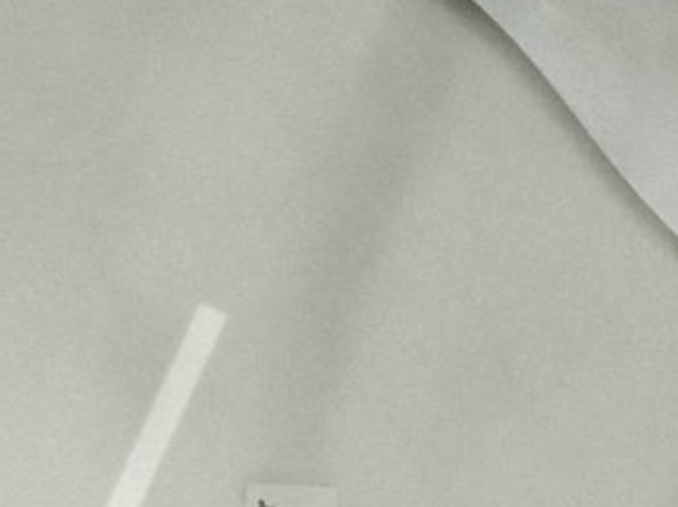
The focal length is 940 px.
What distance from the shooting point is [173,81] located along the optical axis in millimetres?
224

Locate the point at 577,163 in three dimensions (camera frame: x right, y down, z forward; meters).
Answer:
(0.058, -0.022, 0.233)

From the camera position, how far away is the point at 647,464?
240 mm

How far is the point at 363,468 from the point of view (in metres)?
0.234

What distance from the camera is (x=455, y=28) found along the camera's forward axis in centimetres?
22.8

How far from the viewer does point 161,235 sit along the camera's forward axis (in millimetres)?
226

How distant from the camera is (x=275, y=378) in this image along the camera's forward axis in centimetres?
23.1

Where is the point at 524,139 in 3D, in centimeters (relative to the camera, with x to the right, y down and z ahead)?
(4.5, -2.8, 23.2)

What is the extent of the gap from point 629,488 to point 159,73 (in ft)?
0.507

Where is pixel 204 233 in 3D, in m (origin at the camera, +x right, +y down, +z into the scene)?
(-0.033, -0.005, 0.227)

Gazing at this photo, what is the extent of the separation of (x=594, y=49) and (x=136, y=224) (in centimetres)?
11.8

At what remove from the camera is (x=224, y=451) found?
0.231 m

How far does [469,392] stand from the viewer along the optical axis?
0.771 feet

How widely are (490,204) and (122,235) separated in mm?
90

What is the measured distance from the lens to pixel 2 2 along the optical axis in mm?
219

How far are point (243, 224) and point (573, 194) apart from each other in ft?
0.265
